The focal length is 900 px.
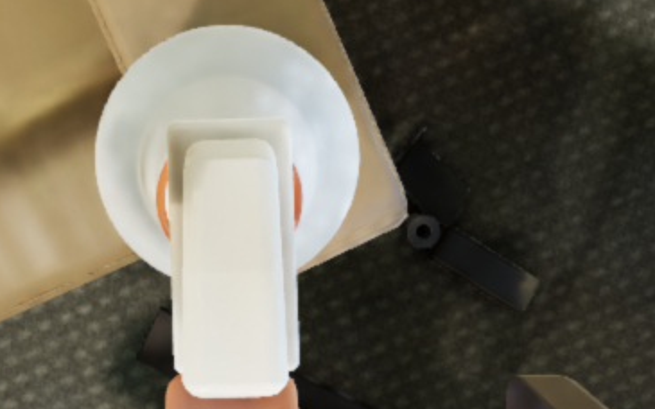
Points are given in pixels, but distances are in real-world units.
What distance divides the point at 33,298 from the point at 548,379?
0.630 m

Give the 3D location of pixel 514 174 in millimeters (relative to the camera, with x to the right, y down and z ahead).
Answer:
(236, -40, 1193)

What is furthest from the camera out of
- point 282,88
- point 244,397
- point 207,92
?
point 282,88

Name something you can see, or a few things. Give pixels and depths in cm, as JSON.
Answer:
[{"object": "clamp", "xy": [447, 246], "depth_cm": 116.1}]

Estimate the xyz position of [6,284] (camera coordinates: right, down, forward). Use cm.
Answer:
(-24.3, 6.1, 66.0)

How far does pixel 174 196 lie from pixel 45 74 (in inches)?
21.13

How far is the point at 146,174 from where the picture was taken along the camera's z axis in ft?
0.742

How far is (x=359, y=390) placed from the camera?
1190 mm

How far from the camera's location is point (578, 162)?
1.205 m

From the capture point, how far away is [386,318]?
3.889ft

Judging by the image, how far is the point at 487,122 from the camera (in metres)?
1.179

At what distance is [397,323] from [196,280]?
107.2cm

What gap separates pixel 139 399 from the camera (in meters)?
1.144

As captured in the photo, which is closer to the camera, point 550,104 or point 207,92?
point 207,92

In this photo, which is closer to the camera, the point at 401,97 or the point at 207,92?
the point at 207,92

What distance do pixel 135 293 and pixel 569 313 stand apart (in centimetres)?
56.2

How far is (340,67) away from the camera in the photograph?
43.7cm

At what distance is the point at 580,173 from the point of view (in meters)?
1.207
